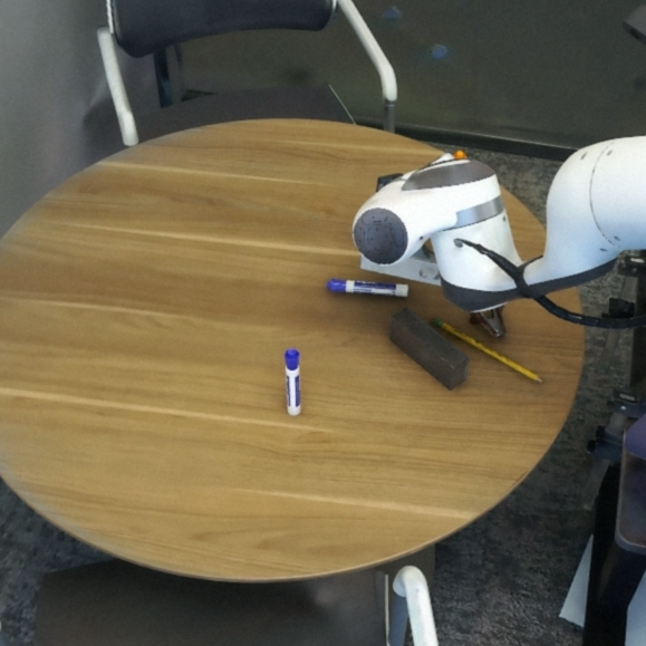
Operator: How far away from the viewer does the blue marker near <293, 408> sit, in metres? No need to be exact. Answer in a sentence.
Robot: It's roughly 1.3 m from the lens.
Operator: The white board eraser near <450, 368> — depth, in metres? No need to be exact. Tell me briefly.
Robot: Close to 1.4 m.
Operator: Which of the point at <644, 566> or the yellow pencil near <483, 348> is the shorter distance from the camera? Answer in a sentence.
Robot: The yellow pencil near <483, 348> is in front.
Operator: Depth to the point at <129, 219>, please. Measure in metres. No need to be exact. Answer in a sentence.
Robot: The depth is 1.6 m.
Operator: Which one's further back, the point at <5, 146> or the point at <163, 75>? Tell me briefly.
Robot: the point at <163, 75>
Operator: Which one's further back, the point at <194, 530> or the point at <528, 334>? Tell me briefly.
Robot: Probably the point at <528, 334>.
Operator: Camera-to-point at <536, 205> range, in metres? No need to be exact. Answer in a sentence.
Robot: The depth is 2.7 m.
